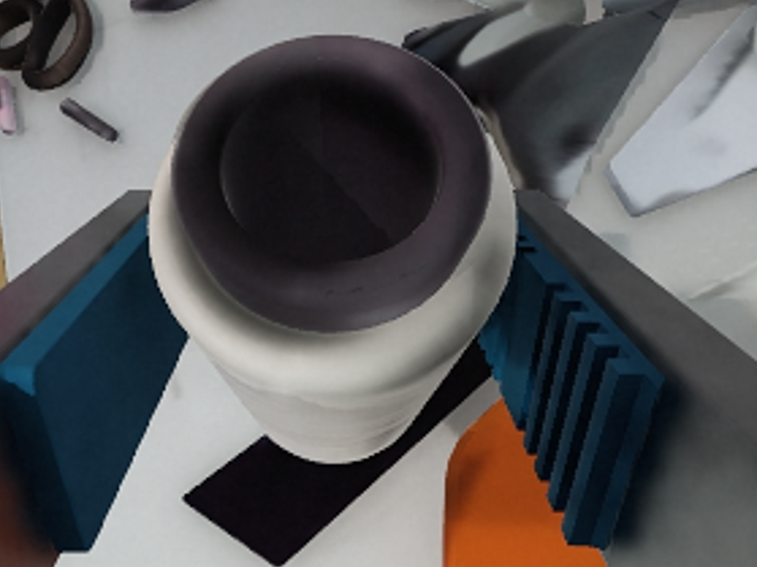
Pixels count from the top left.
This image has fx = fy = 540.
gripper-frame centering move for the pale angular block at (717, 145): 239 mm to the right / 36 mm down
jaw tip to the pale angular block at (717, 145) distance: 357 mm
